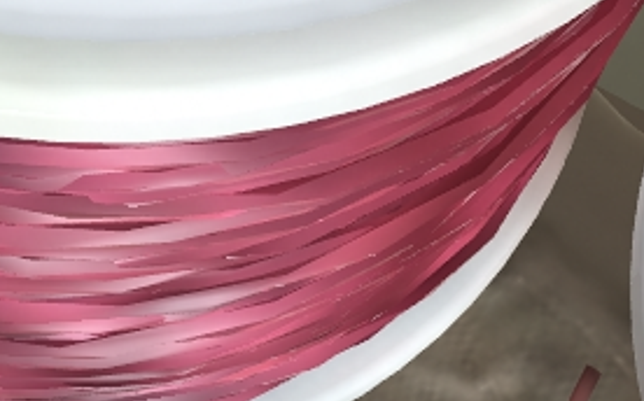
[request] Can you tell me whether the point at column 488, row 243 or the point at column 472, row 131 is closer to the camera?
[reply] The point at column 472, row 131 is in front.
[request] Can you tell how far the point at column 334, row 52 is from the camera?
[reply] It's about 0.165 meters away.
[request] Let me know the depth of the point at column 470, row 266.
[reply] Depth: 0.258 meters.
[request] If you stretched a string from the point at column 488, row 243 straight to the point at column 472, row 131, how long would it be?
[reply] That's roughly 0.065 meters.
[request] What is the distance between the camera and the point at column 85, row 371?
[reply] 0.222 meters, roughly.
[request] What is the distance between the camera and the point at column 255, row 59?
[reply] It's 0.164 meters away.
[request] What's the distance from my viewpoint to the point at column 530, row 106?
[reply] It's about 0.209 meters away.
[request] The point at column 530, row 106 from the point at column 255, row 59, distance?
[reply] 0.051 meters
